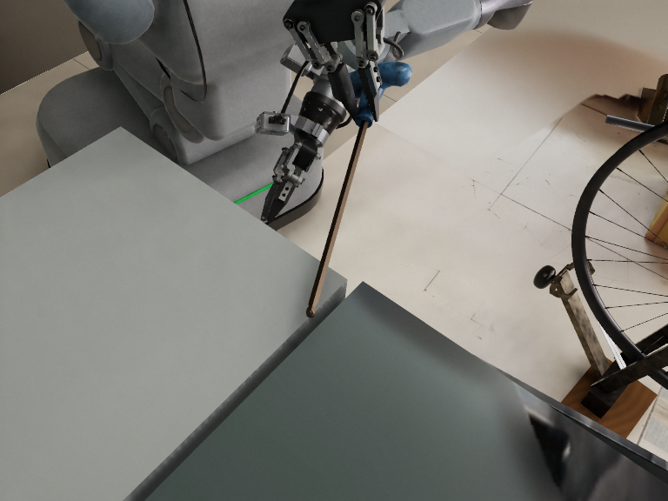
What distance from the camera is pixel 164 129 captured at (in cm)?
137.1

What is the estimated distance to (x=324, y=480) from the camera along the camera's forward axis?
448 mm

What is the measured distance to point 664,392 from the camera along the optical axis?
141.2cm

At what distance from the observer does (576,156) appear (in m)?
1.90

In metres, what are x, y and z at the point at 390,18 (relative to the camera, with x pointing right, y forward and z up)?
(0.086, 0.951, 0.348)

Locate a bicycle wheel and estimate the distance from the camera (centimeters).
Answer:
[586,275], 124.6 centimeters

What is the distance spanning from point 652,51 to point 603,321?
1.49m

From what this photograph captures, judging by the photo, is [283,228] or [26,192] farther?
[283,228]

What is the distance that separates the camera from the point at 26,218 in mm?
583

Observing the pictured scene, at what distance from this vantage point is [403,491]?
447mm

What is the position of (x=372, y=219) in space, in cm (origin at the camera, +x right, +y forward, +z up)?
(10.3, 168.6, 8.2)

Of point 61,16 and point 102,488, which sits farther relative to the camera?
point 61,16

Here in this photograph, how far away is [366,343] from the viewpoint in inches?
20.57

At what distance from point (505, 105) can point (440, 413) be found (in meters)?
1.73

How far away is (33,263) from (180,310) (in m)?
0.14

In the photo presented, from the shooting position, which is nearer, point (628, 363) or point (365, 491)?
point (365, 491)

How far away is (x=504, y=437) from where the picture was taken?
0.48m

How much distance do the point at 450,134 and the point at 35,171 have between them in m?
1.19
